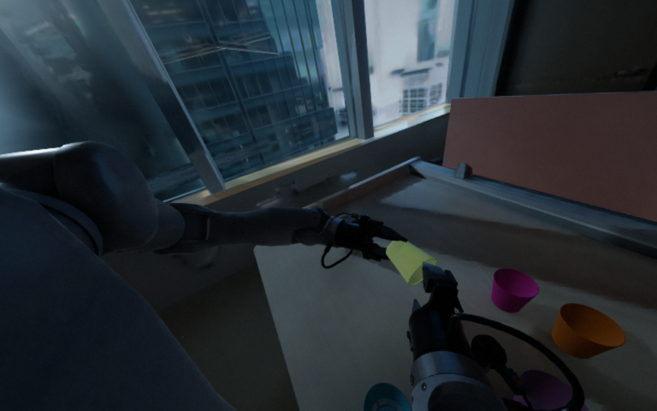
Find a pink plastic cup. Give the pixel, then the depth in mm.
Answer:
(508,285), 496 mm

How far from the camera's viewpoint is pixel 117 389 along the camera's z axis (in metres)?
0.11

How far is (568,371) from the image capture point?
0.591ft

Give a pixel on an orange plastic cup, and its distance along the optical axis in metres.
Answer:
[600, 334], 0.378 metres

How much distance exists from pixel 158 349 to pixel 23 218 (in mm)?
115

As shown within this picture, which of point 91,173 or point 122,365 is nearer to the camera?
point 122,365

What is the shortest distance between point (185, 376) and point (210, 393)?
0.149 feet

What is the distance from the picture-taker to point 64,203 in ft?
0.49

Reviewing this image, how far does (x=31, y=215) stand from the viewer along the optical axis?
0.346 feet

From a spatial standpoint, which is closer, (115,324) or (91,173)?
(115,324)

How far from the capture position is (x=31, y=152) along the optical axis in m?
0.17

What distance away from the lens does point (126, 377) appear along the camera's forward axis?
11.6 cm

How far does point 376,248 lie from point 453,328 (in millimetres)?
287

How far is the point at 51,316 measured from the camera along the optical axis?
9.5cm

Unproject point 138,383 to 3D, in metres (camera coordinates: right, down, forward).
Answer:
(-0.116, 0.108, 0.121)

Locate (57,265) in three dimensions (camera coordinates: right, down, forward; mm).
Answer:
(-146, 32, 107)

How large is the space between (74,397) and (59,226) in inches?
3.66

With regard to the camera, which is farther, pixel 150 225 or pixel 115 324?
pixel 150 225

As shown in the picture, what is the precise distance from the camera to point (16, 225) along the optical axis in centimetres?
9.7

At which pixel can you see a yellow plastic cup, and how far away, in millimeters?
[400,254], 417 millimeters
